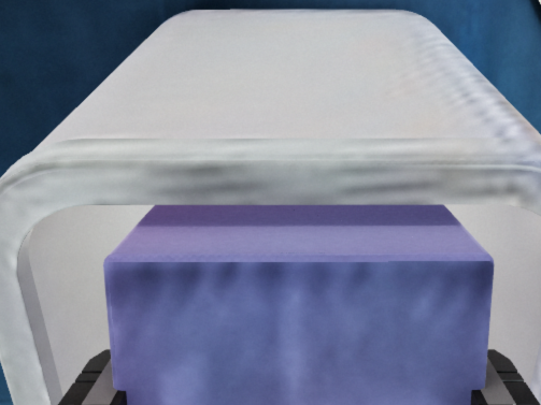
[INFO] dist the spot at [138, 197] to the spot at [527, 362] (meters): 0.12
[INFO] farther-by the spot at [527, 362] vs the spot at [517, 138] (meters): 0.04
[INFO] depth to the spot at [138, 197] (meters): 0.13
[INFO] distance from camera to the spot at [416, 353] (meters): 0.12
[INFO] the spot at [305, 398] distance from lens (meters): 0.12
